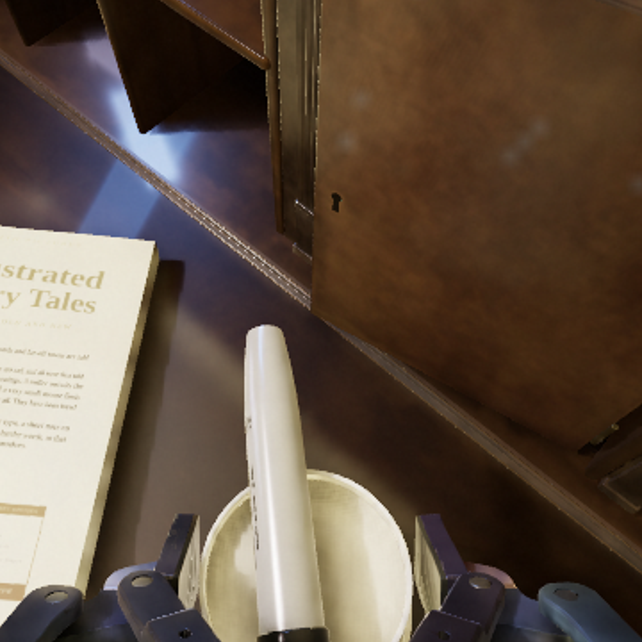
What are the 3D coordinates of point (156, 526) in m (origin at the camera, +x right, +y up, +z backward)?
(-0.079, -0.098, -0.313)

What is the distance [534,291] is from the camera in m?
0.243

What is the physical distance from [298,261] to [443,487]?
0.146 m

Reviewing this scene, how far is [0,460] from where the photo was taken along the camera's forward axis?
30.1cm

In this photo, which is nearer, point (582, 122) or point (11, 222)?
point (582, 122)

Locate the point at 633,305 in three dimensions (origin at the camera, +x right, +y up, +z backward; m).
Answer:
(0.103, 0.005, -0.222)

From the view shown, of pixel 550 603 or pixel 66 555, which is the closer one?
pixel 550 603

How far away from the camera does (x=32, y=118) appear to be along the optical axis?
423 mm

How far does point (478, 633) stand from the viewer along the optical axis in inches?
5.36

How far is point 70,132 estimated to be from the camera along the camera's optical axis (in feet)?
1.374

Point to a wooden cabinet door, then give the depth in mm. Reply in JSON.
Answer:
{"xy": [607, 122], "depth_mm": 171}

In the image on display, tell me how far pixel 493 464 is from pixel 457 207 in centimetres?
15.6

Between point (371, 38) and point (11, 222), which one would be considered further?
point (11, 222)

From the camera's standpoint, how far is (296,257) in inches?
14.87

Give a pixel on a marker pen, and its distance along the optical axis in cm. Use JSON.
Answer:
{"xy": [279, 505], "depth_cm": 17.4}

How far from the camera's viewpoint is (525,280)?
241mm

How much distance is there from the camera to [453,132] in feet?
0.659

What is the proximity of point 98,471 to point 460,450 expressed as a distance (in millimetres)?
176

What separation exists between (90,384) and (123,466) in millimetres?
44
